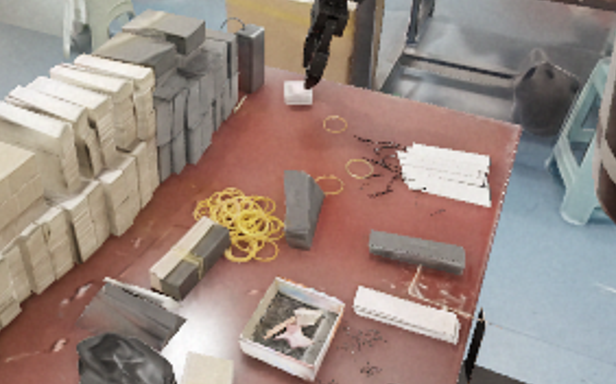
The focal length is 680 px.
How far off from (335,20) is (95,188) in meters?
0.516

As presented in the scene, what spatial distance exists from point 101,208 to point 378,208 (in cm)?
42.7

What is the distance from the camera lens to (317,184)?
1106 millimetres

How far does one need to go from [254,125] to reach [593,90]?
1.411m

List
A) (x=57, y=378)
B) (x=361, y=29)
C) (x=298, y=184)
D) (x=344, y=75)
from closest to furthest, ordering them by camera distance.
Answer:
(x=57, y=378), (x=298, y=184), (x=361, y=29), (x=344, y=75)

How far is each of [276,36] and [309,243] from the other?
4.930 ft

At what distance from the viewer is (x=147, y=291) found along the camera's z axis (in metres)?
0.914

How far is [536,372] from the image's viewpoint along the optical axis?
5.959 feet

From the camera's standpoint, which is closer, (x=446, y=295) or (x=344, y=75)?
(x=446, y=295)

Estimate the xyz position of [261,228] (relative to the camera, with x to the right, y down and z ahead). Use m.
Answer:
(-0.074, 0.052, 1.043)

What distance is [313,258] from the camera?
1.004 meters

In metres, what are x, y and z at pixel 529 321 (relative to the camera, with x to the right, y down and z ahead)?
(0.574, 0.331, 1.931)

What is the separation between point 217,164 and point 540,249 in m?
1.305

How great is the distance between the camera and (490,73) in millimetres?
2726

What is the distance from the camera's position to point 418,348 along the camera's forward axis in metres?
0.904

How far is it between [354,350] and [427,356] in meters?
0.088

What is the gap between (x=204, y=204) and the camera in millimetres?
1075

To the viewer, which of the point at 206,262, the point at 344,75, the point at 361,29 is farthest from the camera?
the point at 344,75

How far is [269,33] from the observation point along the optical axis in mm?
2379

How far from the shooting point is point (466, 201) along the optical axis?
1.116 metres

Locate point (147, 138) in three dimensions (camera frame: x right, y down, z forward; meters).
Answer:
(-0.248, -0.083, 1.016)

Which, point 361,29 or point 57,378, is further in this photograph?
point 361,29

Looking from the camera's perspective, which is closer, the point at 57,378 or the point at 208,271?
the point at 57,378
